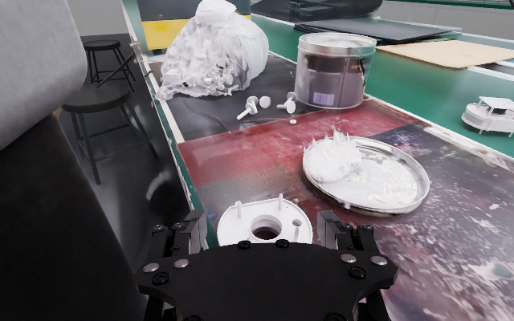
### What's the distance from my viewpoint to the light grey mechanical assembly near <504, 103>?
Maybe 15.0 in.

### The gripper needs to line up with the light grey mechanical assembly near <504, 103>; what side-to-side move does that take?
Close to 14.6 in right.

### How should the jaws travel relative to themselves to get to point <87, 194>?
Roughly 5.8 in left, 0.0 in up and 2.2 in forward.

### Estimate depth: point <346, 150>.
Its depth is about 12.0 in.

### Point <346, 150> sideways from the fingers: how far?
Just about 4.1 in right.

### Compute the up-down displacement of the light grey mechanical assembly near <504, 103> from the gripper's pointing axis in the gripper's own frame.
3.5 in up in the tool frame.

